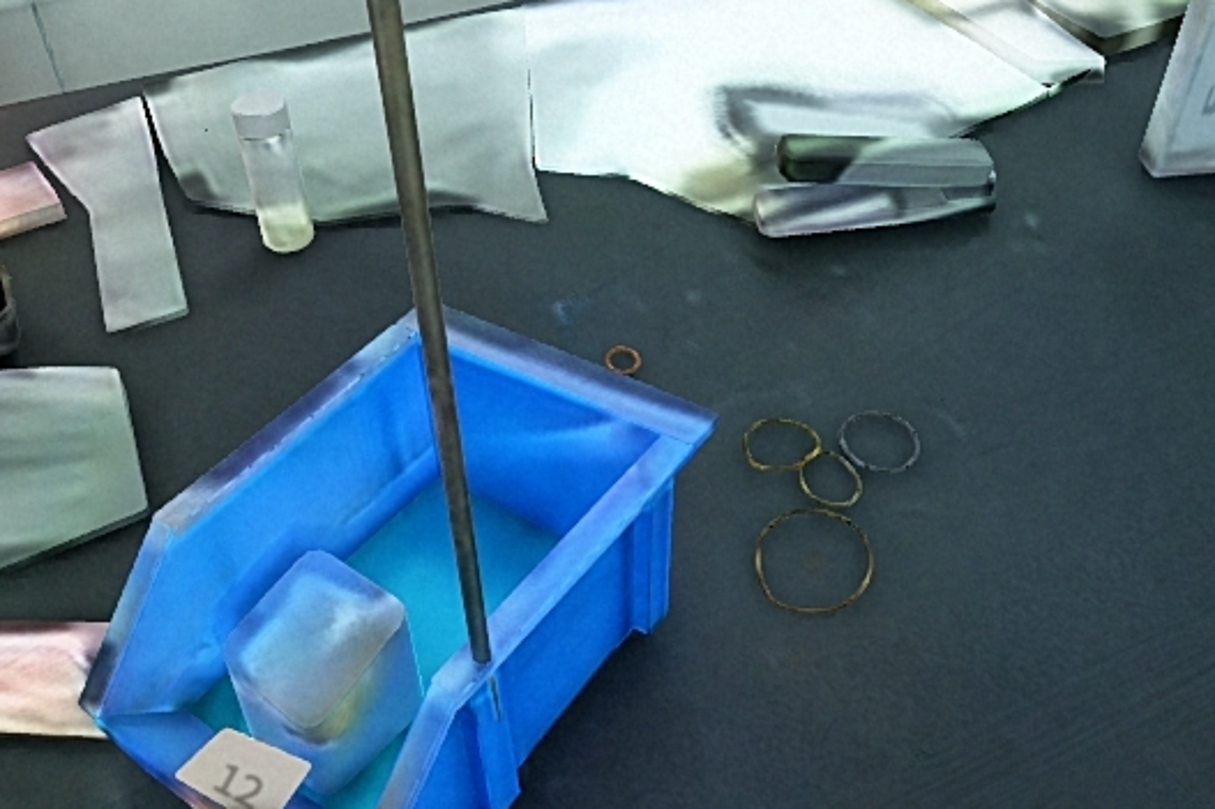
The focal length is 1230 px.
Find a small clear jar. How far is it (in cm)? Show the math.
Location: (263, 139)
Edges: (255, 92), (294, 250)
Apparent span = √((294 − 255)² + (250 − 92)²) = 163 px
Physical span ≈ 7.9 cm
Depth = focal length × physical span ÷ apparent span = 1230 × 7.9 ÷ 163 = 59.6 cm
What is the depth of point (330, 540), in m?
0.470
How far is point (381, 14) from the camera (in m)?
0.211
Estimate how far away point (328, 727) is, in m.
0.392
